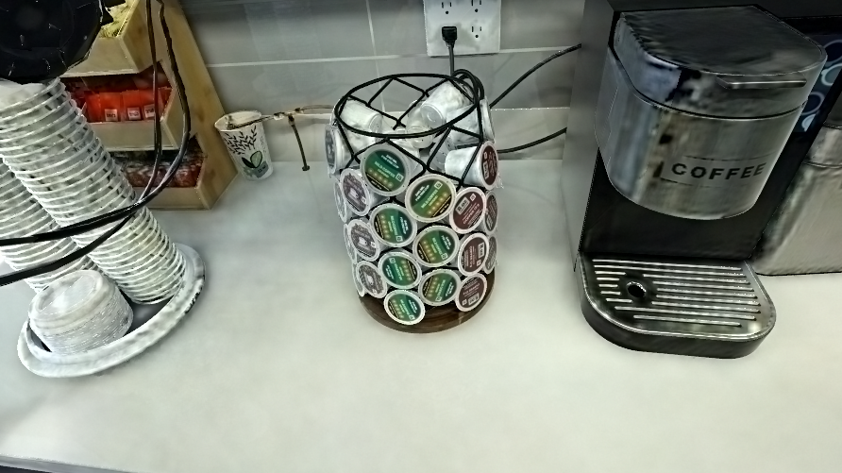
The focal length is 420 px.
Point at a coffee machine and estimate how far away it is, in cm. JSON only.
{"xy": [771, 53], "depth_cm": 31.0}
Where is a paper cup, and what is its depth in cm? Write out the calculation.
Location: (248, 144)
Edge pixels: (235, 111), (250, 181)
Size in pixels = sqrt((250 - 235)^2 + (181 - 111)^2) = 72 px
Physical size ≈ 13.9 cm
Distance from the camera = focal length * physical size / size in pixels = 420 * 13.9 / 72 = 81.1 cm
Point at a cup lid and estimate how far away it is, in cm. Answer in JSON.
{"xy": [85, 300], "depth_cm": 51.6}
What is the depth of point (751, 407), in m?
0.431
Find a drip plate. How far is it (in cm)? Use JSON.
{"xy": [698, 303], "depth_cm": 48.4}
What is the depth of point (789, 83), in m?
0.276
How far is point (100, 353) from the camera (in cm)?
53.0
